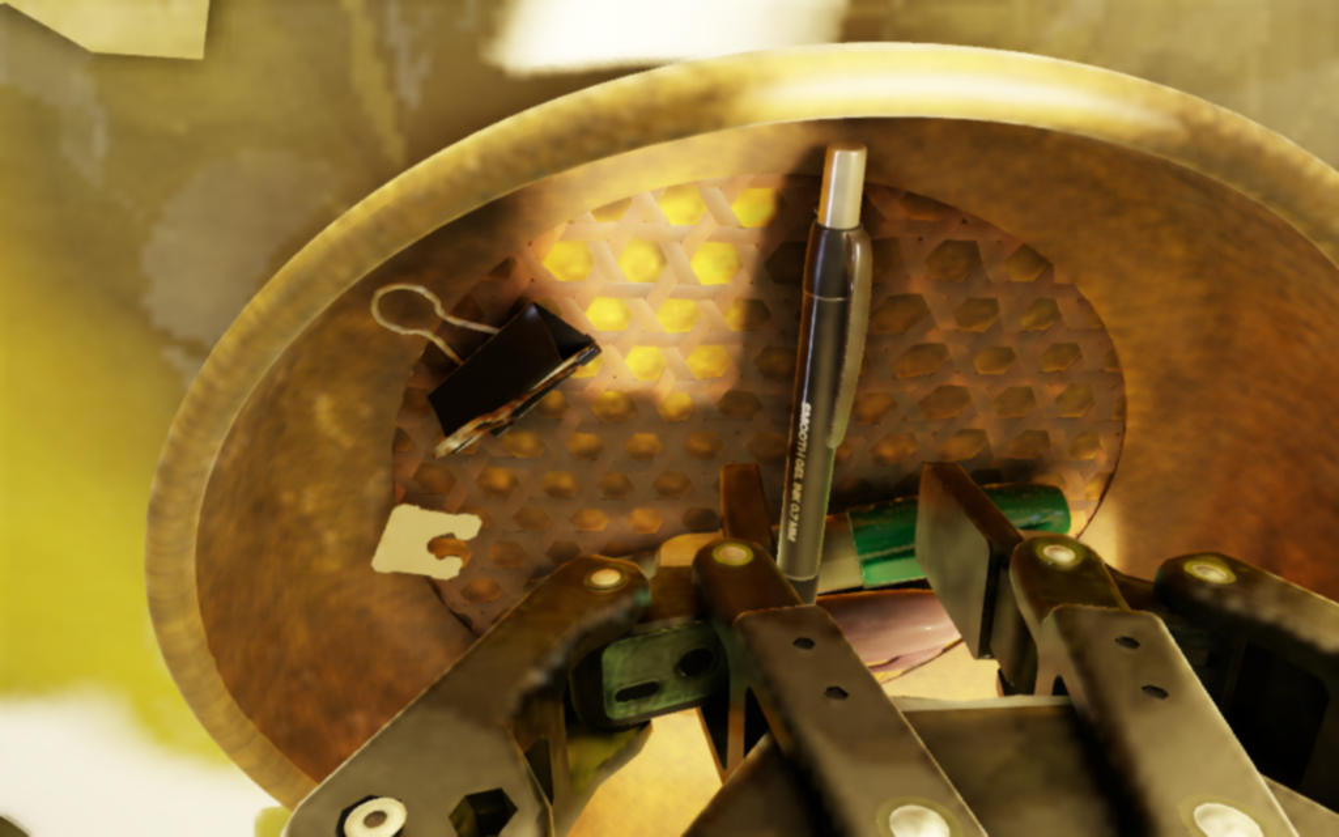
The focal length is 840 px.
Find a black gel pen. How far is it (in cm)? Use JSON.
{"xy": [823, 392], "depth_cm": 16.7}
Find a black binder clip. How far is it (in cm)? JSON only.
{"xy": [508, 379], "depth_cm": 17.0}
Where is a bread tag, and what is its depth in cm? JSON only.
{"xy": [398, 553], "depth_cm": 21.3}
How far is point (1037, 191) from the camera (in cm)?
15.5
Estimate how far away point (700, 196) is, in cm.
16.1
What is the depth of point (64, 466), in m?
0.210
